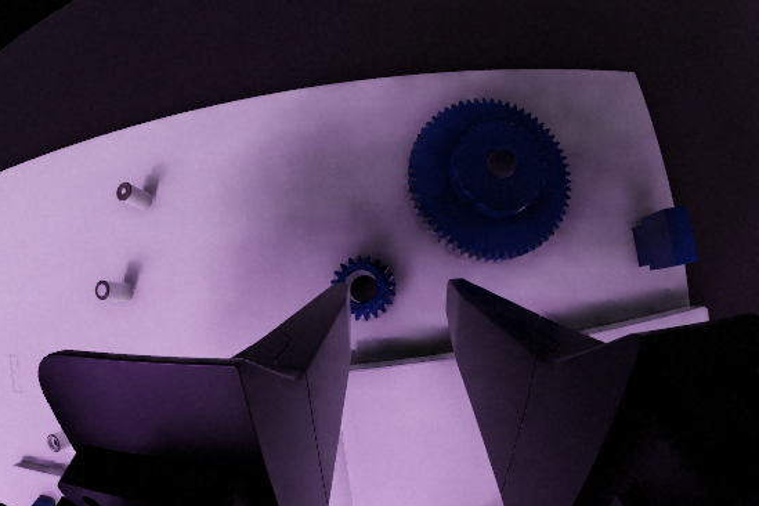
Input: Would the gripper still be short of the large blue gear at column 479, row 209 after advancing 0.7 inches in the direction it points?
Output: Yep
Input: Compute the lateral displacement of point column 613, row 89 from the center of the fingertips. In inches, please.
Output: 4 inches to the right
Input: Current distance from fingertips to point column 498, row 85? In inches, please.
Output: Approximately 4 inches
